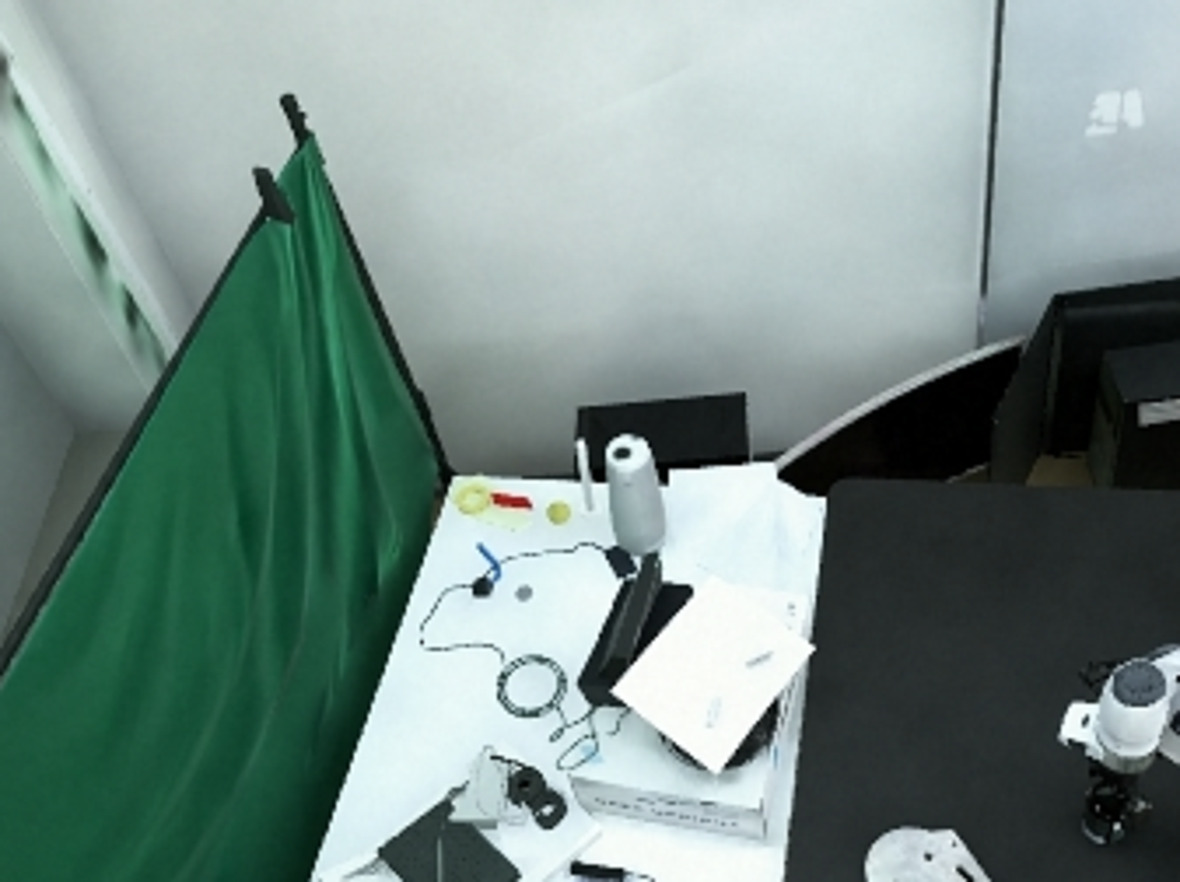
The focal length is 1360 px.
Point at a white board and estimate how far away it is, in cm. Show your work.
Location: (712, 691)
Edges: (662, 630), (763, 710)
Size in the image = √((763 - 662)² + (710 - 630)²) = 129 px
Physical size ≈ 21.1 cm
Distance = focal length · physical size / size in the image = 1360 · 21.1 / 129 = 222.4 cm
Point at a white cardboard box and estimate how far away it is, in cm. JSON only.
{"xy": [674, 792], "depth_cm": 219.9}
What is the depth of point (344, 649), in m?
2.593
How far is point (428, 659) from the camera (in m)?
2.583
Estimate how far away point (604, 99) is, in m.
2.854
